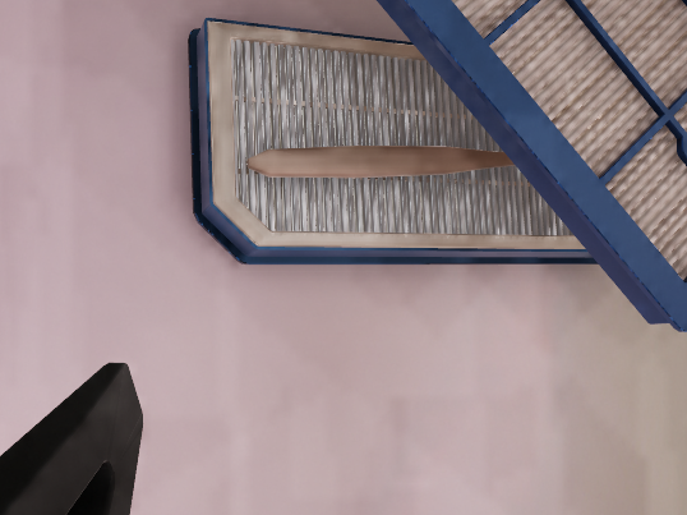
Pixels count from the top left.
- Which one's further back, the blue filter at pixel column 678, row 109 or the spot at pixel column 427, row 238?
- The spot at pixel column 427, row 238.
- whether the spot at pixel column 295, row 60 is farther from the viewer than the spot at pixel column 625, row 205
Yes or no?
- Yes.
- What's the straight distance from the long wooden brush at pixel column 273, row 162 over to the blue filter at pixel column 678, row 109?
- 130 millimeters.
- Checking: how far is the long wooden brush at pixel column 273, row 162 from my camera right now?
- 273 millimeters.
